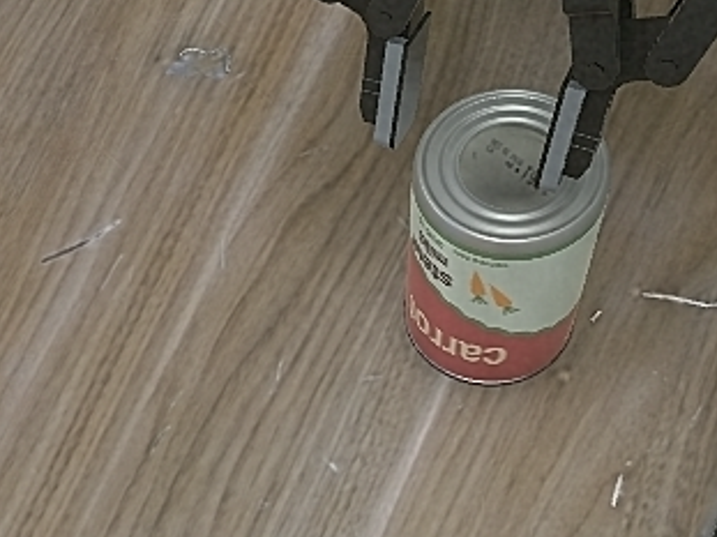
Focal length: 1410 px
### Seen from the camera, which is farther off, the point at (676,201) or the point at (432,240)?
The point at (676,201).

### What's the camera depth reading for the soup can at (517,277)? A rough figure will do.
49 cm.

### Can you estimate how far the point at (702,259) is from the soup can at (517,277)? A rough figure will do.
13 cm.

### What's the z-distance of the point at (695,448) from the camera? A rough figure will do.
55 cm.

### whats closer to the camera the point at (630,72) or the point at (702,259)
The point at (630,72).

### From where this photo was taken, how far away is the point at (612,510)? A rough figure will do.
53 cm.

